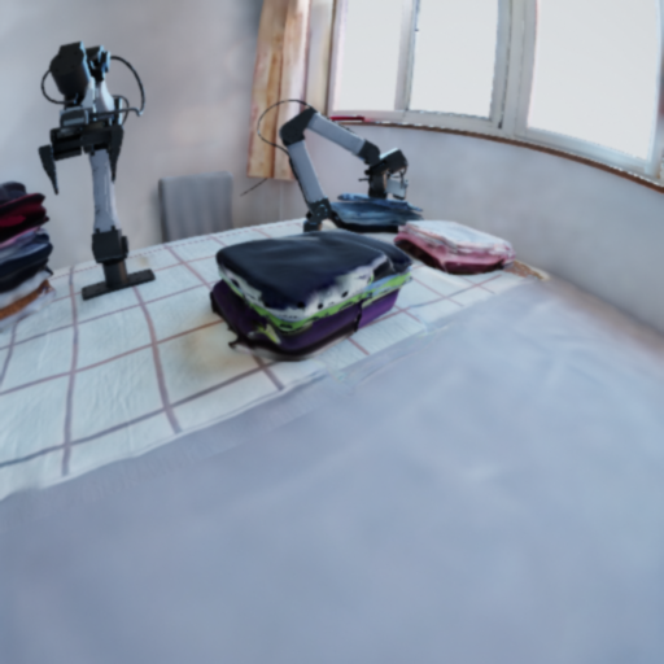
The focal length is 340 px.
Query: Identify the one closer to the camera: the folded dark garment seen at (322, 263) or the sliding window sash seen at (499, 90). Answer in a sentence.
Result: Checking the folded dark garment seen at (322, 263) against the sliding window sash seen at (499, 90), the one with less depth is the folded dark garment.
Query: How far into the scene is the folded purple garment seen at (292, 339), counting from the camera? Answer in a sentence.
Result: The folded purple garment seen at (292, 339) is at a depth of 51 cm.
Query: Figure out whether the folded brown sweater seen at (17, 306) or the folded blue jeans seen at (388, 201) is nearer the camera. Answer in a sentence.
Result: Of the folded blue jeans seen at (388, 201) and the folded brown sweater seen at (17, 306), the camera is closer to the folded brown sweater.
